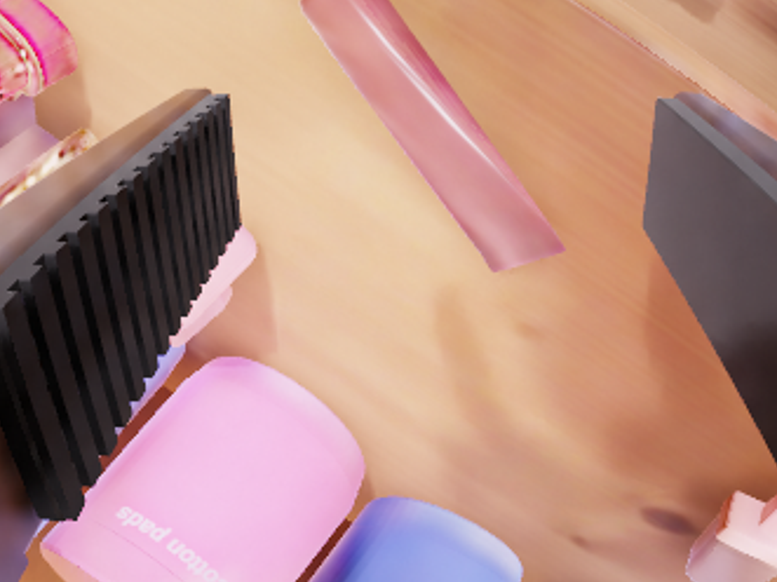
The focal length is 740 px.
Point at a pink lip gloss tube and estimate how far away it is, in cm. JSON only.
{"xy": [360, 36], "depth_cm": 16.8}
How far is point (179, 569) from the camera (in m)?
0.251
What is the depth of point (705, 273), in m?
0.080
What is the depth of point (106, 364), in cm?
6.1
